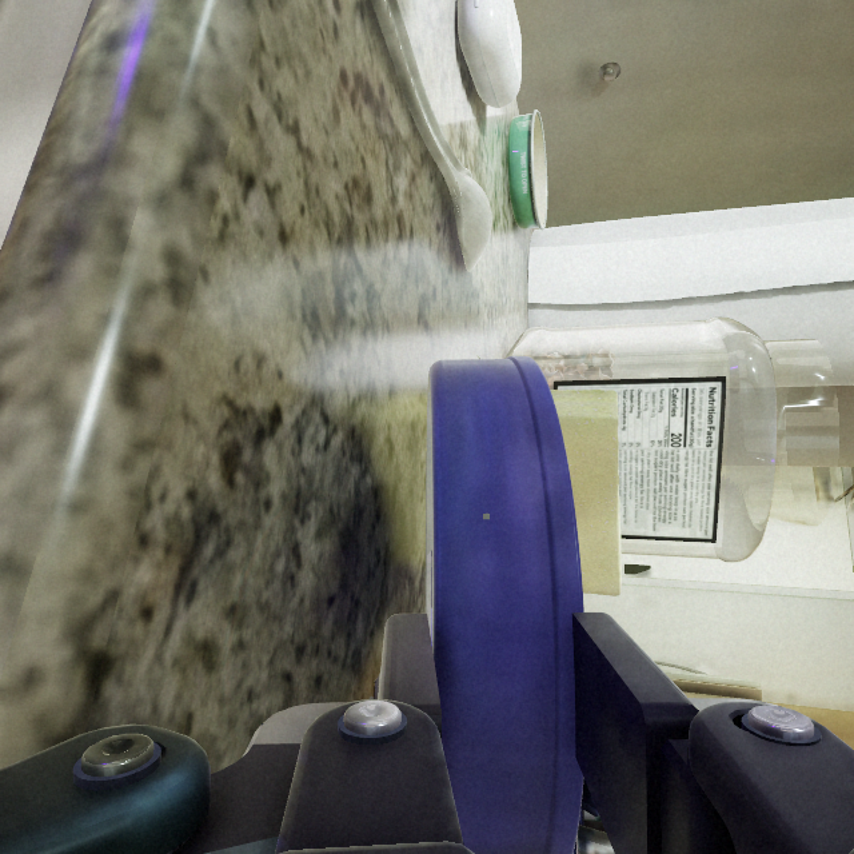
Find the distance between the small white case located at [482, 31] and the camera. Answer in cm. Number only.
26.2
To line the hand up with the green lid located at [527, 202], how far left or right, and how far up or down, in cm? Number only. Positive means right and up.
5.2, 18.7
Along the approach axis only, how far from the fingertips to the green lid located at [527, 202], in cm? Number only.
29.3
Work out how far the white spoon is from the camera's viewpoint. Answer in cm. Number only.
25.3
